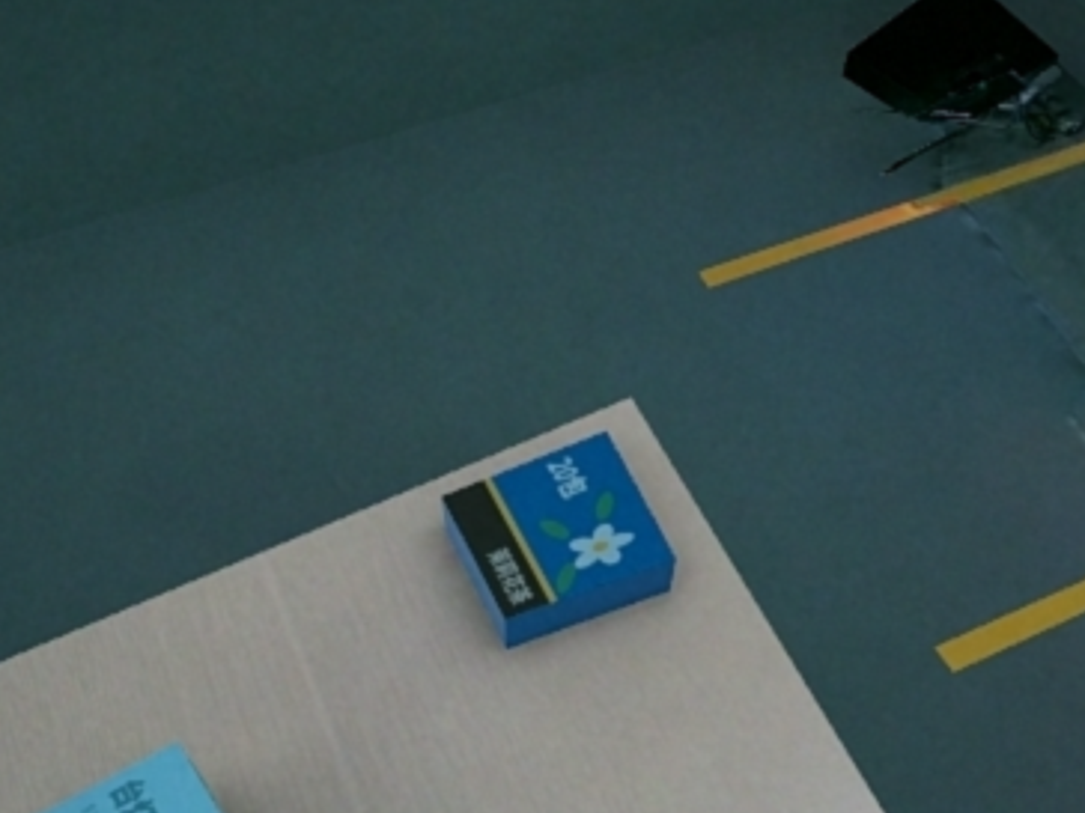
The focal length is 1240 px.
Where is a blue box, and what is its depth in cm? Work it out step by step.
Position in the image: (567, 537)
Endpoints: (468, 577), (649, 506)
Size in the image = √((649 - 468)² + (577 - 506)²) = 194 px
Actual size ≈ 14.6 cm
Depth = focal length × actual size / size in the image = 1240 × 14.6 / 194 = 93.3 cm
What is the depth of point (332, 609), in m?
0.932
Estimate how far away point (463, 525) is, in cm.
91.8
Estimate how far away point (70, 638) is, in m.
0.905
